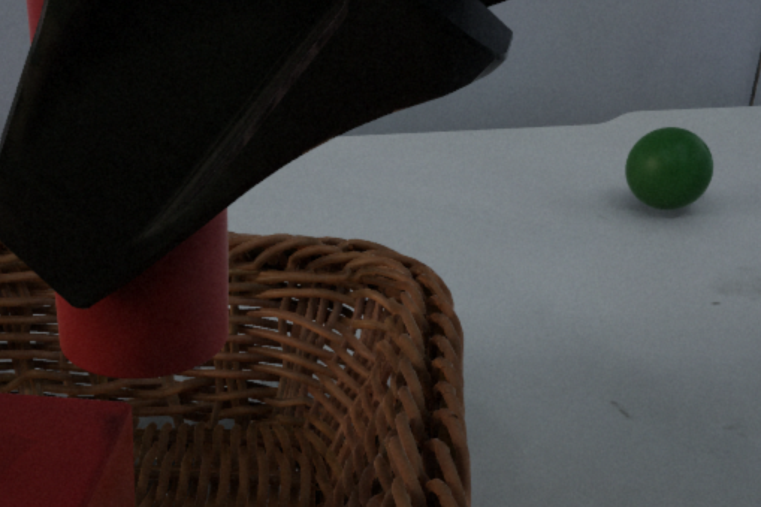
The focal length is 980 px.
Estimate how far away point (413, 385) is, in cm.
22.0
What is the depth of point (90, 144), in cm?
12.9
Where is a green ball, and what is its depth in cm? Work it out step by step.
Location: (676, 177)
Edges: (669, 127), (669, 210)
Apparent size = 210 - 127 = 83 px
Real size ≈ 4.4 cm
Distance = focal length × real size / apparent size = 980 × 4.4 / 83 = 52.0 cm
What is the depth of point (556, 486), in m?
0.297
